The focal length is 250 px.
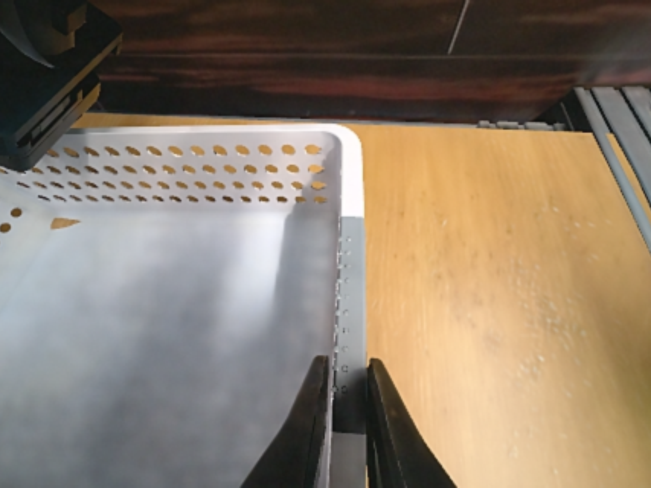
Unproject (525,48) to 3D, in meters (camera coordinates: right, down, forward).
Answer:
(0.189, -0.185, 0.233)

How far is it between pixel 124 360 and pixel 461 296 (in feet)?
0.78

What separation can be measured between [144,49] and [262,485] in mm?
394

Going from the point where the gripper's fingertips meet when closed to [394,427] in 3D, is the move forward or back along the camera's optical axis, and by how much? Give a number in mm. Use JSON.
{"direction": "back", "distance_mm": 35}

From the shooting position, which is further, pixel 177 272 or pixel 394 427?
pixel 177 272

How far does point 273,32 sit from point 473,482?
0.38m

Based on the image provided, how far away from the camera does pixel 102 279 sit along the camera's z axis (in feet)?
0.67

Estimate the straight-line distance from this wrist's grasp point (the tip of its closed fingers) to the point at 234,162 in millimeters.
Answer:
143

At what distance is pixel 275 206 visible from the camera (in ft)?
0.68

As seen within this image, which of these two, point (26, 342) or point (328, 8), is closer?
point (26, 342)

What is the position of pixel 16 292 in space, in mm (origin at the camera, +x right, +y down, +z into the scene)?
(-245, 38, 205)

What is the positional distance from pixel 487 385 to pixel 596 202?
0.18m

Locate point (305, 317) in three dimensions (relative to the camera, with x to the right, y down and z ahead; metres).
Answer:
(-0.013, 0.052, 0.176)

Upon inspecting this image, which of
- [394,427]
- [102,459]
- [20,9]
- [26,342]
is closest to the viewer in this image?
[394,427]

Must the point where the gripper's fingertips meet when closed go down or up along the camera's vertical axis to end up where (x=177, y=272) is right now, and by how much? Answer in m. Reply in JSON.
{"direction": "up", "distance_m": 0.026}

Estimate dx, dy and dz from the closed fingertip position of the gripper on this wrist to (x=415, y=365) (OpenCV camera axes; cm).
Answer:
(5.1, 3.1, 6.7)

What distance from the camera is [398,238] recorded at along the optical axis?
0.664 feet

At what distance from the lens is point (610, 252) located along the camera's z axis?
0.607 feet

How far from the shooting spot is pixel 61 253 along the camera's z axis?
0.22m

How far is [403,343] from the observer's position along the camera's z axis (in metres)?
0.17

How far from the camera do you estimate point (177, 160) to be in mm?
171

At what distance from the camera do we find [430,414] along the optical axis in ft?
0.50

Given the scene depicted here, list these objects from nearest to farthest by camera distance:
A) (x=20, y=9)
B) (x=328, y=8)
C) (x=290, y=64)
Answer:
1. (x=20, y=9)
2. (x=328, y=8)
3. (x=290, y=64)

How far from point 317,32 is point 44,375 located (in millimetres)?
349

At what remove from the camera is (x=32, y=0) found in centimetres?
9.3

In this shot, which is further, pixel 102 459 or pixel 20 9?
pixel 102 459

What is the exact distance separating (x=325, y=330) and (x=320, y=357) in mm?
80
